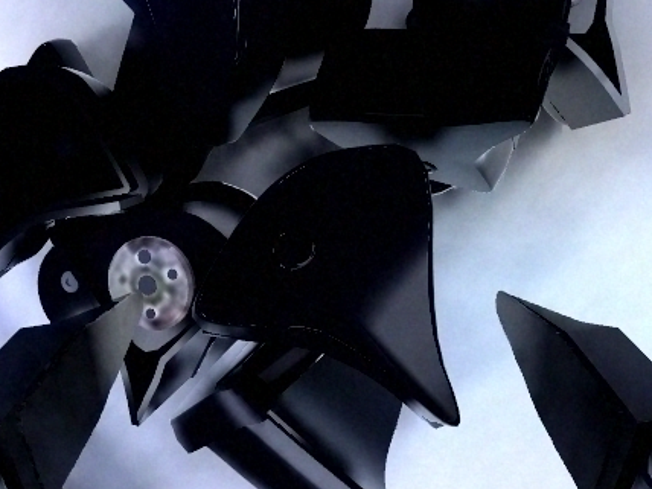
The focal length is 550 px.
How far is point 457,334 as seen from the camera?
0.635ft

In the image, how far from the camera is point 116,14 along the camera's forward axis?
7.69 inches

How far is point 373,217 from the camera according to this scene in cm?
11.9

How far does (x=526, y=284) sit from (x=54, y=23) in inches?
8.54

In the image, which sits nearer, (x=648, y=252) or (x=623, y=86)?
(x=623, y=86)

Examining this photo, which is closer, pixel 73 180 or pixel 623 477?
pixel 623 477

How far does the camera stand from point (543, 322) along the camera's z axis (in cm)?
9.4

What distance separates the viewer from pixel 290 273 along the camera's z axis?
0.12 metres

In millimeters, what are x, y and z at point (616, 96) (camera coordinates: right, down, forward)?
(73, -36, 121)

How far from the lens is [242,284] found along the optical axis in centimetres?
11.8

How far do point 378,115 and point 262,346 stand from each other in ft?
0.23

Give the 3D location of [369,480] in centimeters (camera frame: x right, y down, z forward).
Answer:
(1.3, 6.9, 14.9)

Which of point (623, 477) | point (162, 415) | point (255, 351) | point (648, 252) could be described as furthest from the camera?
point (162, 415)

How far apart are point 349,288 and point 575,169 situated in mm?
111

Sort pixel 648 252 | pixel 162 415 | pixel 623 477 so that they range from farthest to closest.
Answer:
1. pixel 162 415
2. pixel 648 252
3. pixel 623 477

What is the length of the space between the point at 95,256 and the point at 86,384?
7.0cm

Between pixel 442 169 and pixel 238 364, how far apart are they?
3.15 inches

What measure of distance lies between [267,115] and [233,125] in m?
0.02

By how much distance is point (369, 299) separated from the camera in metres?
0.12

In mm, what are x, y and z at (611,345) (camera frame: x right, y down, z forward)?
(46, 17, 80)

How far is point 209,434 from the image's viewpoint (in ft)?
0.53

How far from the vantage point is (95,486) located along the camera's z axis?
224 mm

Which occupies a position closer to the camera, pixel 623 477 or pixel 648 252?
pixel 623 477
